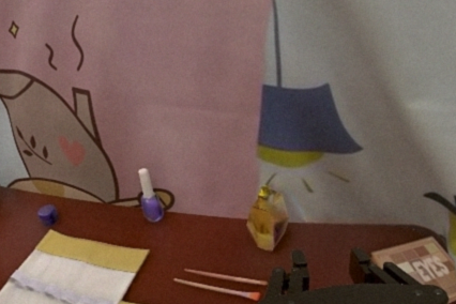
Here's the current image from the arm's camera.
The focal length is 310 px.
Tell me how to nudge the arm so it's aiming right at the orange-tipped makeup brush at column 257, row 294. I need it in centimetres. Answer in JSON. Use signs: + is right and up.
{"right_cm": -4.5, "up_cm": -10.3}

how much sideways and how much vertical for the gripper to target the spot at pixel column 52, row 264
I need it in centimetres. Answer in JSON. Use signs: + is right and up.
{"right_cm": -33.2, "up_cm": -10.2}

Tell me the sideways offset of the gold perfume bottle at column 275, row 219 relative to the end effector. I need it in centimetres. Answer in JSON. Positive means right.
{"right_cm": -2.3}

Give the lateral move that would center the gripper on the purple nail polish bottle at column 149, row 204. I need it in centimetres. Answer in JSON. Positive means right.
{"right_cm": -20.6}

How far forward until the jaws are level with the gold perfume bottle at column 275, row 219, in centimetres? Answer in JSON.
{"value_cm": 19.1}

